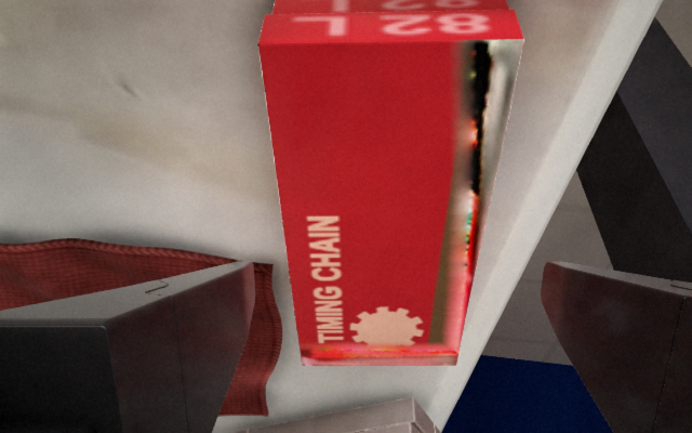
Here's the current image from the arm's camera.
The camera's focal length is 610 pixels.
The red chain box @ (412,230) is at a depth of 17 centimeters.
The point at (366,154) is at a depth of 15 centimeters.
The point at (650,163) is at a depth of 72 centimeters.
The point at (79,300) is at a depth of 9 centimeters.
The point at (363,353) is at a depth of 22 centimeters.
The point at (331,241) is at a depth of 18 centimeters.
